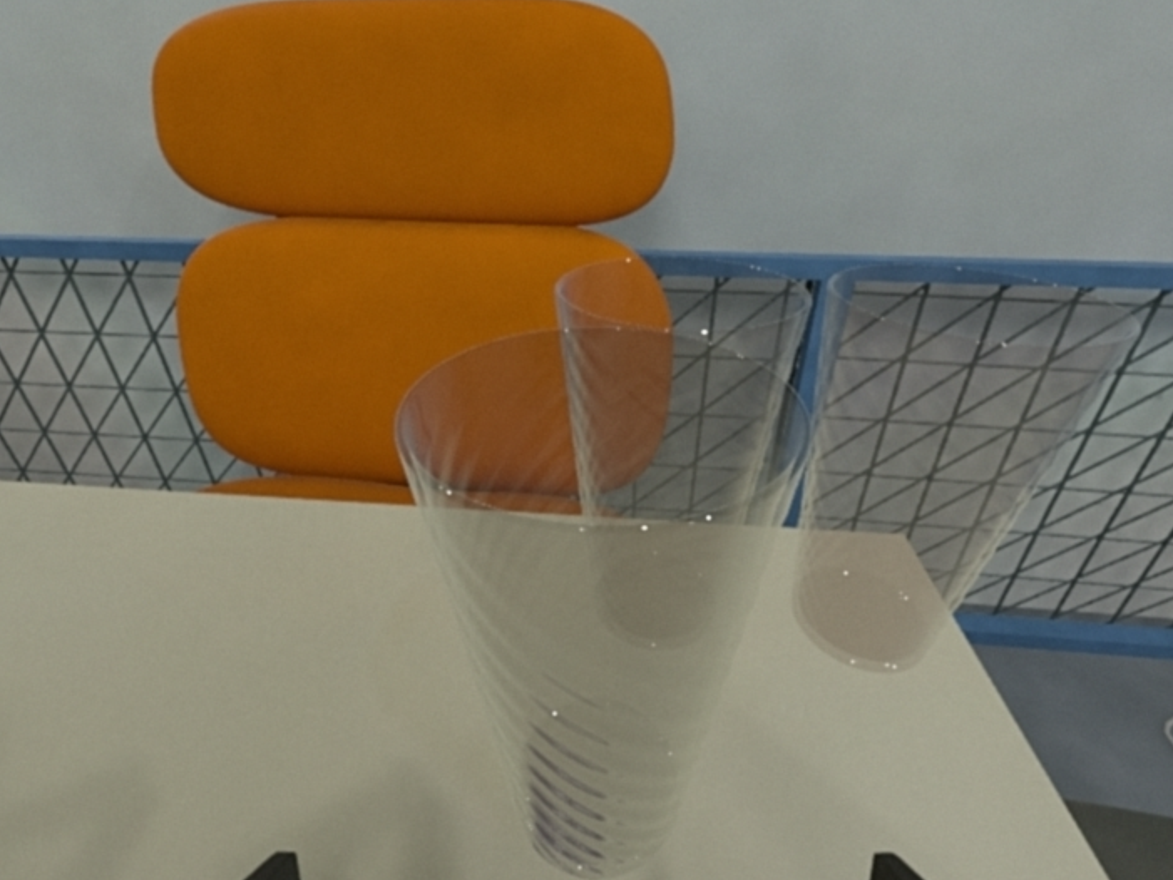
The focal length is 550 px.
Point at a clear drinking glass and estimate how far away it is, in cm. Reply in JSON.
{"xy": [640, 449], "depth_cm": 16.4}
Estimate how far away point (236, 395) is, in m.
0.744
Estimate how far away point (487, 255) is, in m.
0.682
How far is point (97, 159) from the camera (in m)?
0.907
